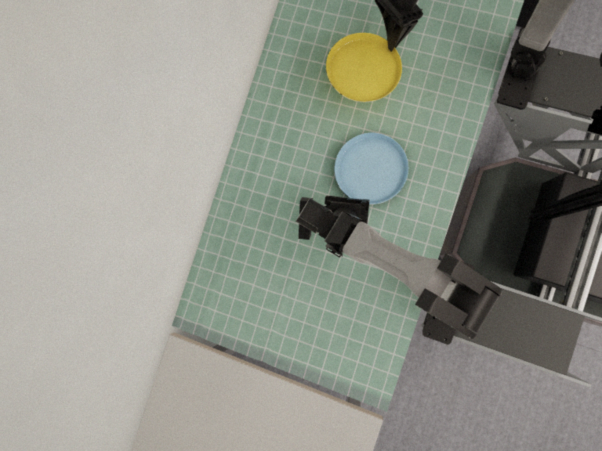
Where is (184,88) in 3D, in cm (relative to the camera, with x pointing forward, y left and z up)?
(85.6, 22.8, 26.9)

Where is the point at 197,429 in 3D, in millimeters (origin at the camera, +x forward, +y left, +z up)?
(1126, 267, -525)

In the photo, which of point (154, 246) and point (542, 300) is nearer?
point (154, 246)

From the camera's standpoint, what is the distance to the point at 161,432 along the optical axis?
113.9 cm

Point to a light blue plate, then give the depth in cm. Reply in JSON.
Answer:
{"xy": [360, 156], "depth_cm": 111.5}

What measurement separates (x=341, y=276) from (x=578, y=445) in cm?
130.1

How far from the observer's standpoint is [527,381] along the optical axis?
5.585 feet

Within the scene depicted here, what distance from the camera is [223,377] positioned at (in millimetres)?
1129

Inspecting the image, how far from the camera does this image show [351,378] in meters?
1.084

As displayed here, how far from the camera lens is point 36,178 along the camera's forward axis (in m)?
0.566

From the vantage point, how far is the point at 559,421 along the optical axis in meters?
1.674

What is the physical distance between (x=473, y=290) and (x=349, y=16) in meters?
0.839

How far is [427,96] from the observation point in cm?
112.1

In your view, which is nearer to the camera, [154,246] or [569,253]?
[154,246]

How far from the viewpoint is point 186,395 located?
113.8 centimetres

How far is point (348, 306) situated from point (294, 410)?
0.963 ft

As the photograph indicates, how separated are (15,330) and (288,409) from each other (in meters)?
0.687

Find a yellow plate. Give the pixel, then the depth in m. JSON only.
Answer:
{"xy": [349, 59], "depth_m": 1.071}

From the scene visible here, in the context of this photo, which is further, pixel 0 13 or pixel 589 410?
pixel 589 410
